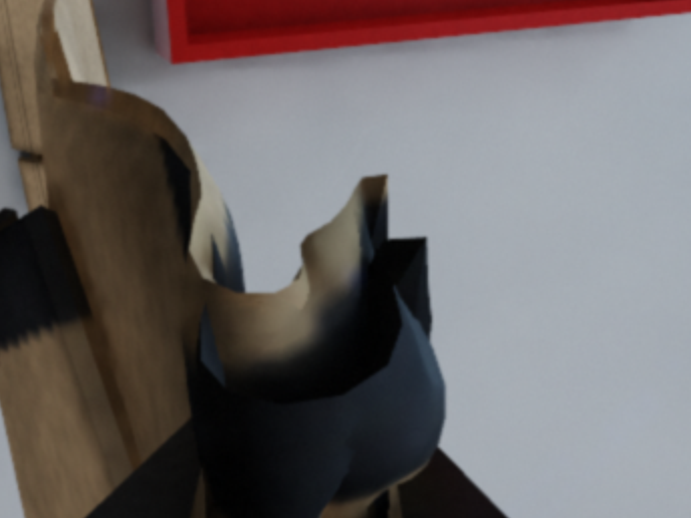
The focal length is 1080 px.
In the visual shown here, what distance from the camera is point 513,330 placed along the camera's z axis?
0.643 meters

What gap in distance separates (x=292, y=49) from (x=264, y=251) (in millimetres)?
119

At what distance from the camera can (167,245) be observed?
0.101m

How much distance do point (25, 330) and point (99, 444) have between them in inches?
0.83

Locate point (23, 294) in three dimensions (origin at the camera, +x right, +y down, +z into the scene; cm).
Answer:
(-4.0, 0.4, 13.3)

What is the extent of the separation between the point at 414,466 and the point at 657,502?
0.701 meters

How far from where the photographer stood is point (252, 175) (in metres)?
0.556

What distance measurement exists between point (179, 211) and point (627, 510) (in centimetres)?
67.1

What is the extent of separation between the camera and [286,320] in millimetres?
69

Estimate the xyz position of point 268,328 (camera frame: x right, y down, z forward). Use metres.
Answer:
(-0.005, 0.004, 0.068)

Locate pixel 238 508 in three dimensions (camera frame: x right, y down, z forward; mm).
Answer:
(-6, 14, 64)

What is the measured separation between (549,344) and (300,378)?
1.977 ft

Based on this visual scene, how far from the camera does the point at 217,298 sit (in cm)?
7.0

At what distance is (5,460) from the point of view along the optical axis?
0.556 meters

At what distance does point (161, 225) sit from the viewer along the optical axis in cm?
10.3

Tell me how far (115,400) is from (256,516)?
65 mm

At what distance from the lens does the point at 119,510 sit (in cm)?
6.6

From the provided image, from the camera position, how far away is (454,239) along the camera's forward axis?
0.611 meters
